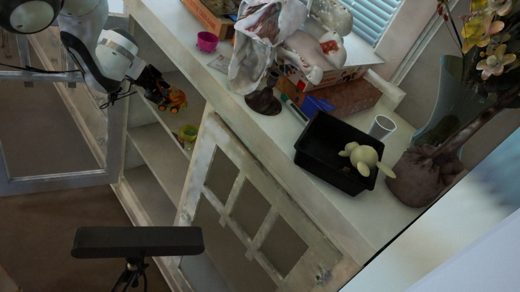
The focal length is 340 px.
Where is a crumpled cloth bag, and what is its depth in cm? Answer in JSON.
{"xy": [273, 29], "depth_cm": 76.5}
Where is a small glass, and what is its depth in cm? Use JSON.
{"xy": [375, 131], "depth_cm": 81.1}
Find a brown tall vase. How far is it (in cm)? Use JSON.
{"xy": [434, 172], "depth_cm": 66.1}
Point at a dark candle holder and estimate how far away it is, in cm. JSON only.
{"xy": [254, 102], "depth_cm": 79.6}
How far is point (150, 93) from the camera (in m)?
1.108
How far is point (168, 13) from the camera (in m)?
0.998
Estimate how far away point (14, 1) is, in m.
0.518
